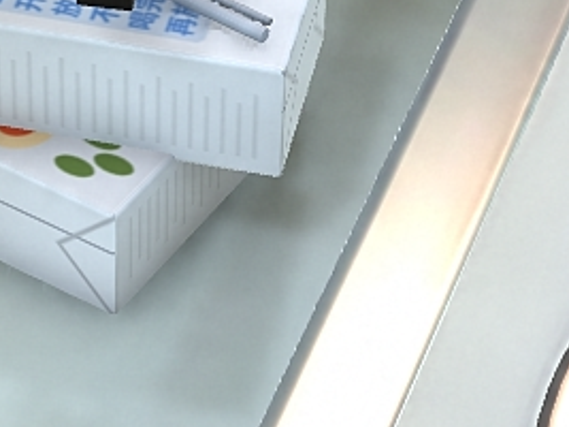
Estimate the distance between the camera and the milk carton seen at (220, 58).
A: 90.9cm
B: 310.9cm
C: 49.1cm
D: 168.1cm
=> A
what depth is the spot at pixel (239, 54) at
A: 181.9cm
B: 91.0cm
C: 363.5cm
D: 45.5cm
=> B
What's the distance to the spot at pixel (26, 71) from the camera position?
A: 92.5cm
B: 135.5cm
=> A
i need the depth for the spot at pixel (26, 129)
A: 199.0cm
B: 94.0cm
=> B
What depth would a depth sensor at the camera report for the spot at pixel (35, 154)?
A: 93.3cm
B: 145.9cm
C: 38.2cm
D: 59.7cm
=> A
Find the depth of the spot at pixel (94, 276).
A: 249.4cm
B: 152.9cm
C: 93.7cm
D: 57.4cm
=> C
